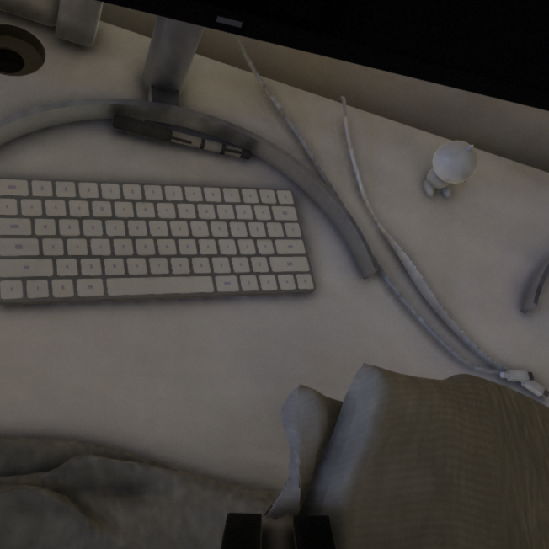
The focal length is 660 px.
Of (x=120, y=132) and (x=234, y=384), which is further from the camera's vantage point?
(x=120, y=132)

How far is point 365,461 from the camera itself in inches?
5.93

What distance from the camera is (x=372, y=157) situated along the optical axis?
740 millimetres

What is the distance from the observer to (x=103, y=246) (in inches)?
21.69

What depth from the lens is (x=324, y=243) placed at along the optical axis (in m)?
0.655

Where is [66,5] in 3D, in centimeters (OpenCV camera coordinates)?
(-19.3, -24.9, 60.9)

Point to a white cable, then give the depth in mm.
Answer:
(410,268), 669 mm

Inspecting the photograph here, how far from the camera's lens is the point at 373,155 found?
0.742 metres

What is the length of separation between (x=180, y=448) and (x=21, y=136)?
1.007 feet

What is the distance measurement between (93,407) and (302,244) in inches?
9.85

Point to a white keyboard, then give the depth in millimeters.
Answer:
[71, 233], 545 millimeters

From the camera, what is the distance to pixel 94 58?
25.81 inches

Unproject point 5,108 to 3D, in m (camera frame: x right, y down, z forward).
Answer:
(-0.241, -0.149, 0.590)

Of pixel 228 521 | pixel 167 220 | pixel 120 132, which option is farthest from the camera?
pixel 120 132

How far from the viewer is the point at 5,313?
50.3cm

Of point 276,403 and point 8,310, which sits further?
point 276,403

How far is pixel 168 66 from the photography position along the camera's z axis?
2.050ft

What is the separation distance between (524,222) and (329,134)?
26.3 centimetres

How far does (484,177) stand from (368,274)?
0.256 meters
